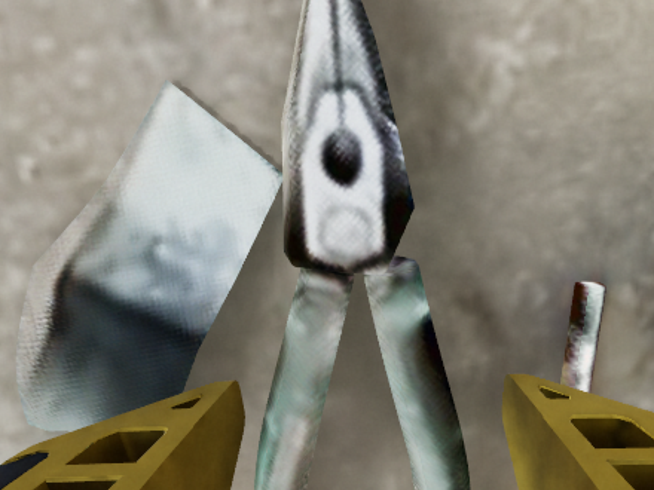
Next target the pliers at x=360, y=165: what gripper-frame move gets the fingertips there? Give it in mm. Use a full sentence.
In the end effector's own frame, reaching the pliers at x=360, y=165 takes a move of 2 mm left, 54 mm up and 7 mm forward.
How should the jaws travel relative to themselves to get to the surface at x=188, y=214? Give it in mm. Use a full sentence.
Relative to the jaws and in their own frame, the surface at x=188, y=214 is 45 mm left, 40 mm up and 15 mm forward.
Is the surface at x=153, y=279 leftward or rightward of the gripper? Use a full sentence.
Measured against the claw, the surface at x=153, y=279 lies left.
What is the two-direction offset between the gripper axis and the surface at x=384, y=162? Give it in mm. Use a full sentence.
The gripper is lined up with the surface at x=384, y=162 once it moves 3 mm right and 54 mm up.
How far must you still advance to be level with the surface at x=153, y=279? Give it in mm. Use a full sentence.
Counting only the direction the gripper points, the surface at x=153, y=279 is ahead of the jaw tips by 9 mm.
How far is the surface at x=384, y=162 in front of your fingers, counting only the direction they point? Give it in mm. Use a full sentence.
The gripper's remaining advance to be level with the surface at x=384, y=162 is 7 mm.
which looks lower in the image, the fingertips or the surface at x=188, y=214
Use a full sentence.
The fingertips are lower in the image.
